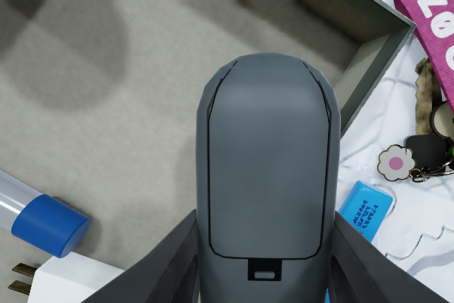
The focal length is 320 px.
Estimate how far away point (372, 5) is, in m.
0.110
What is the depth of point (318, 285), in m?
0.101
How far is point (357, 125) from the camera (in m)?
0.177
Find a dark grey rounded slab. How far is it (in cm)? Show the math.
Pixel: (246, 265)
Edges: (196, 189), (336, 189)
Span in the image = 336 - 196 = 140 px
True span ~ 4.0 cm
Distance from the camera = focal length * true span / span in the image = 320 * 4.0 / 140 = 9.1 cm
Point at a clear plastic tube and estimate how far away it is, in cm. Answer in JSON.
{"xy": [3, 200], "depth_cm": 16.5}
